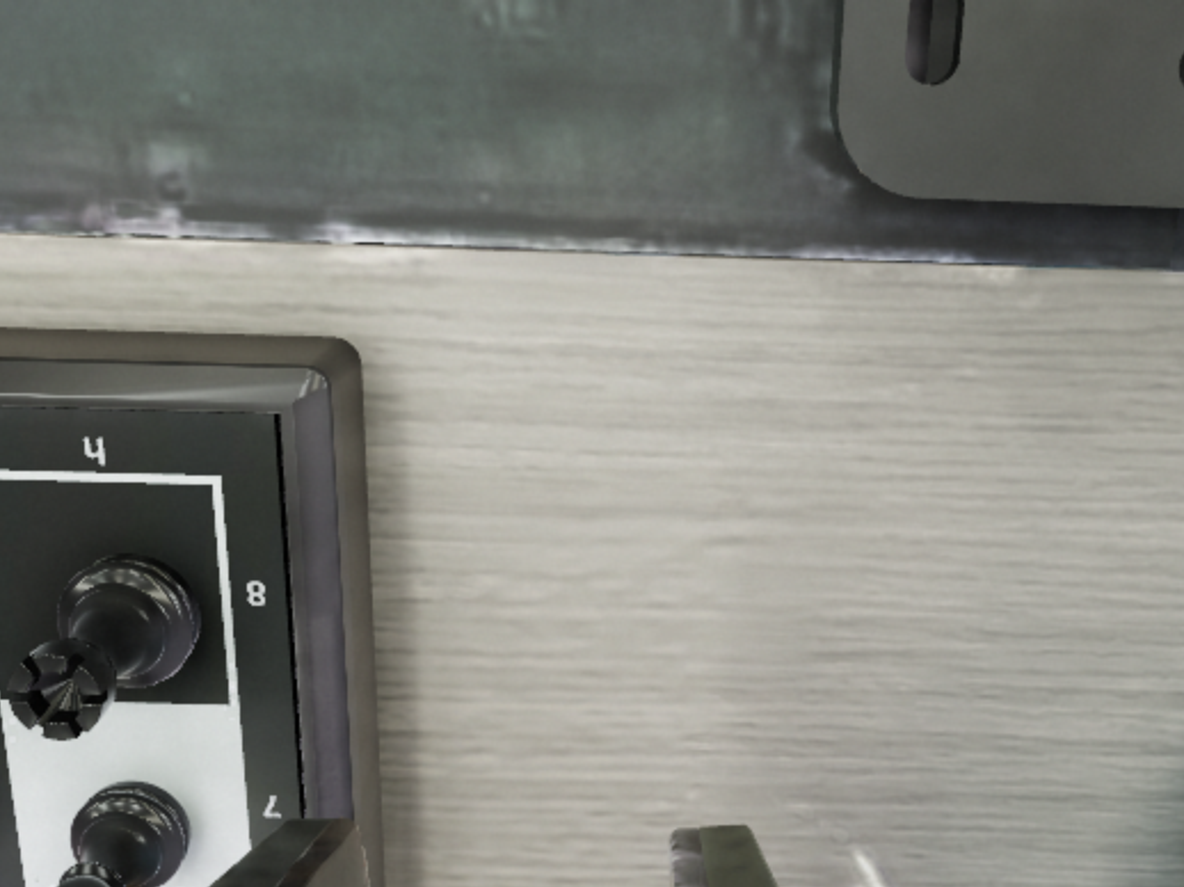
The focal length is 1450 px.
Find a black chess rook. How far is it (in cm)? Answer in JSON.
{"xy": [145, 629], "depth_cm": 18.6}
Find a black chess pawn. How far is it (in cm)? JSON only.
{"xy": [140, 858], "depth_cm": 19.7}
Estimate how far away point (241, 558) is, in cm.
19.3
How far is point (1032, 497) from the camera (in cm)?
20.6
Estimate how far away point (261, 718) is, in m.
0.200
